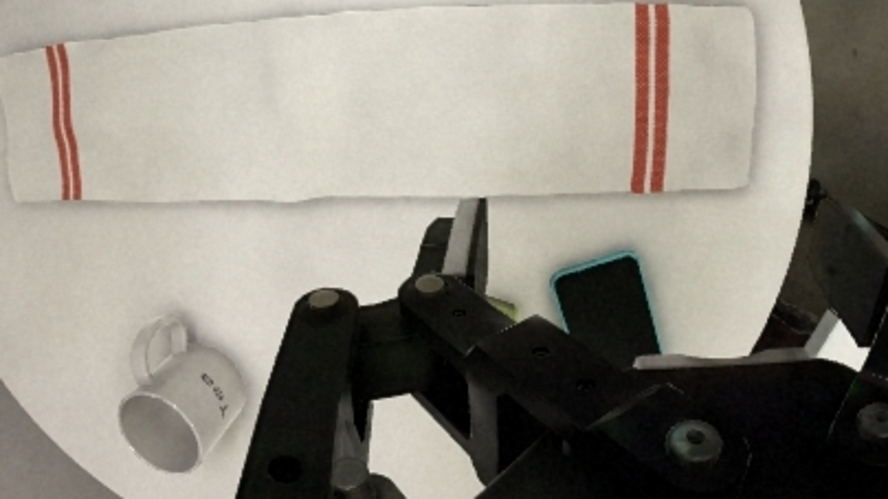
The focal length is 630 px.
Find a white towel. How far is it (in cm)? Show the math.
Location: (390, 97)
Edge pixels: (373, 8), (378, 197)
Size in pixels = sqrt((378 - 373)^2 + (197 - 8)^2) = 189 px
Physical size ≈ 14.1 cm
Depth = focal length * physical size / size in pixels = 630 * 14.1 / 189 = 47.0 cm
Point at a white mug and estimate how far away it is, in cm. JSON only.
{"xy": [174, 416], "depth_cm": 49.6}
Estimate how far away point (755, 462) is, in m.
0.07
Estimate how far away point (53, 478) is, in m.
0.72
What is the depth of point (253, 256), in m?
0.49
